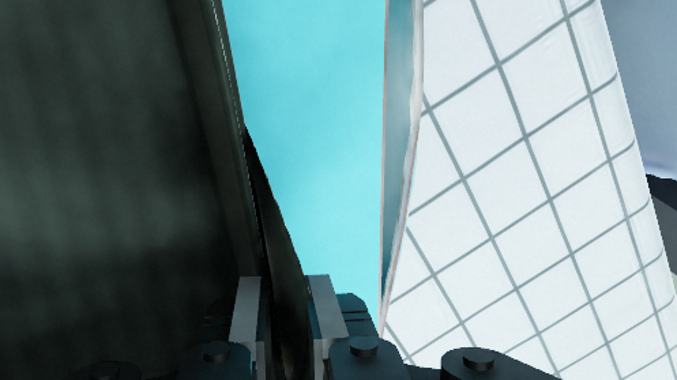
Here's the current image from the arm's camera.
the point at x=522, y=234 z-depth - 381 millimeters
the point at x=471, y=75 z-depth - 316 millimeters
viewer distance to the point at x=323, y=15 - 168 millimeters
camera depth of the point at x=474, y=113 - 328 millimeters
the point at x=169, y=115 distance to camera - 139 millimeters
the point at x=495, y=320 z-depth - 410 millimeters
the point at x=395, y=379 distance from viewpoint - 104 millimeters
